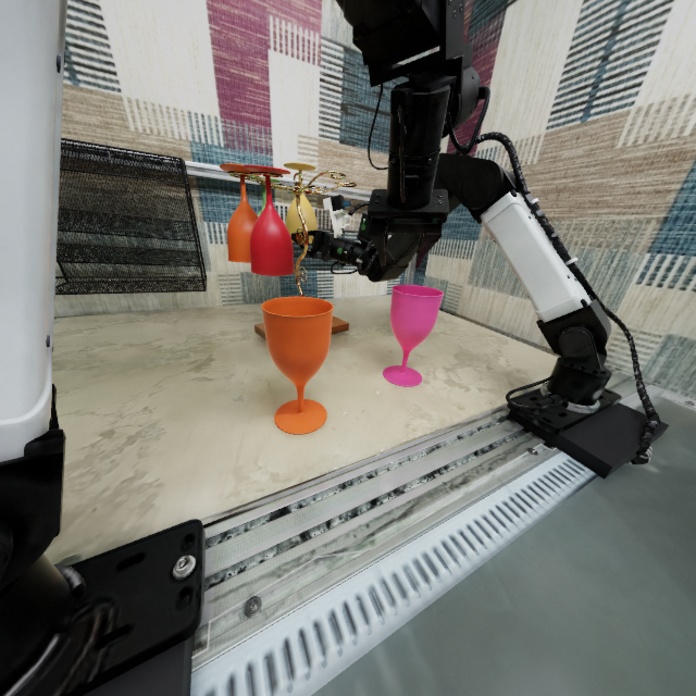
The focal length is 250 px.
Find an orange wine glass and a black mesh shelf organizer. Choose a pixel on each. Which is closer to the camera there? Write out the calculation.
Orange wine glass: pixel (290, 328), depth ≈ 26.7 cm
Black mesh shelf organizer: pixel (59, 260), depth ≈ 62.1 cm
Compare the depths: 26.7 < 62.1
Closer to the camera: orange wine glass
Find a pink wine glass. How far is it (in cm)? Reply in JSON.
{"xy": [420, 318], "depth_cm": 39.6}
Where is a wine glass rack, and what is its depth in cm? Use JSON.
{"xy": [300, 258], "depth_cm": 57.9}
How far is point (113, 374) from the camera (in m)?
0.435
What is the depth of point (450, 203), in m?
0.451
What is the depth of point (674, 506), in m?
0.275
